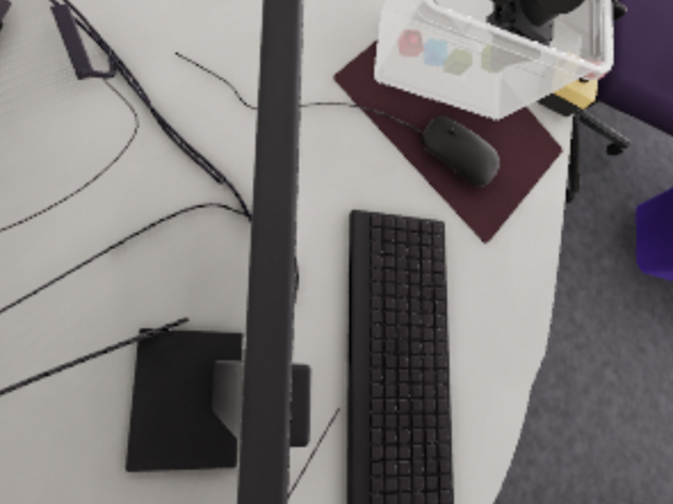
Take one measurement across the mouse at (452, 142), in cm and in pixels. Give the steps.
Physical size ≈ 12.5 cm
Edges: (429, 124), (493, 175)
Apparent size = √((493 − 429)² + (175 − 124)²) = 82 px
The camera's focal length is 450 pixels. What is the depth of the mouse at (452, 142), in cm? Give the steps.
Depth = focal length × physical size / apparent size = 450 × 12.5 / 82 = 68.6 cm
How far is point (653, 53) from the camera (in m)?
1.314
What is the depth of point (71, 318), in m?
0.523
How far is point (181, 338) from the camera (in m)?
0.544
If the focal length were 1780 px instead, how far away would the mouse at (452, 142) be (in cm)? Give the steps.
Depth = focal length × physical size / apparent size = 1780 × 12.5 / 82 = 271.3 cm
